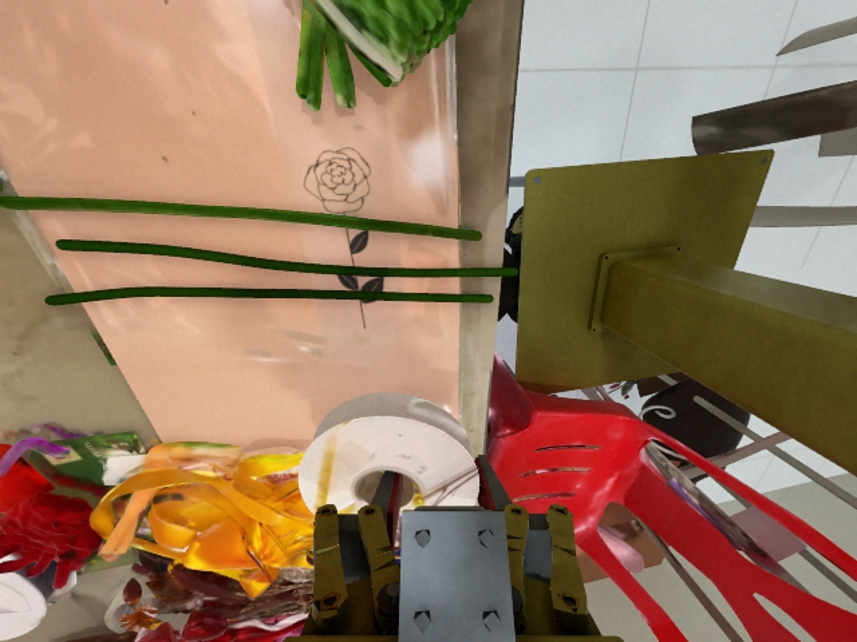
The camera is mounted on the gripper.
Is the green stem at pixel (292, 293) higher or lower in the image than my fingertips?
The green stem at pixel (292, 293) is higher in the image.
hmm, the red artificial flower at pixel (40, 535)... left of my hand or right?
From what I can see, left.
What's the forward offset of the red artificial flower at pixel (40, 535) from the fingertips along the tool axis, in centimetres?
3.2 cm from the fingertips.
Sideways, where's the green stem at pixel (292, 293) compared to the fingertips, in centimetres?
10.7 cm to the left or so.
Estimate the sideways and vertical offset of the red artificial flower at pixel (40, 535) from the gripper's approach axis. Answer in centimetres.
You'd move 30.9 cm to the left and 6.8 cm down.
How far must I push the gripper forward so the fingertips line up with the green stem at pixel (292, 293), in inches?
0.9 in from the fingertips.
